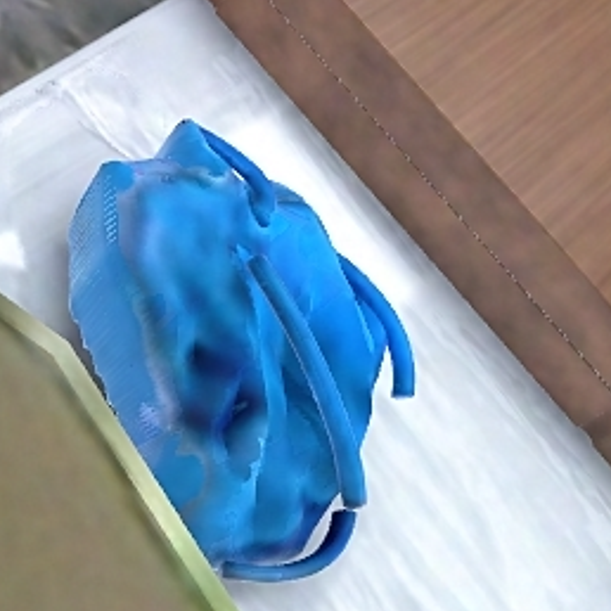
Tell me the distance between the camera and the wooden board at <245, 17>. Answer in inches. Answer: 19.3
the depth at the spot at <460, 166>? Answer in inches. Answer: 18.4
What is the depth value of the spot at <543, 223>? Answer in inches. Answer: 18.1
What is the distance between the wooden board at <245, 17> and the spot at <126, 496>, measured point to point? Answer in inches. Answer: 13.4
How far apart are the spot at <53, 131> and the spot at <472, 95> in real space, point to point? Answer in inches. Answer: 6.1
